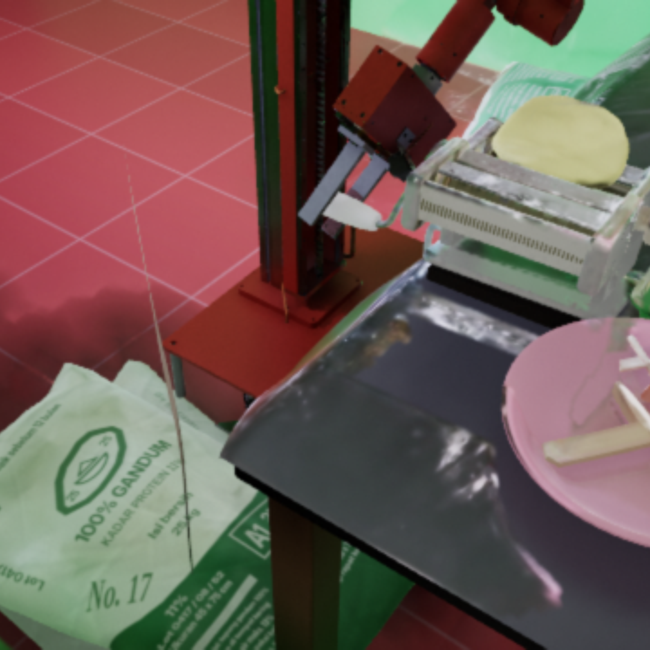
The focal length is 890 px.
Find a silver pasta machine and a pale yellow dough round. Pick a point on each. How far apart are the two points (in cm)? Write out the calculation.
Silver pasta machine: pixel (564, 275), depth ≈ 82.6 cm
Pale yellow dough round: pixel (567, 123), depth ≈ 80.8 cm
Offset in the image plane ≈ 13.6 cm
Depth offset = 82.6 − 80.8 = 1.8 cm
Distance = √(offset in the image plane² + depth offset²) = √(13.6² + 1.8²) = 13.7 cm
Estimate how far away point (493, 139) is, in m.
0.80
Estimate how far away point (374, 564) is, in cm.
138.5
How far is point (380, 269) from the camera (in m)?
1.81
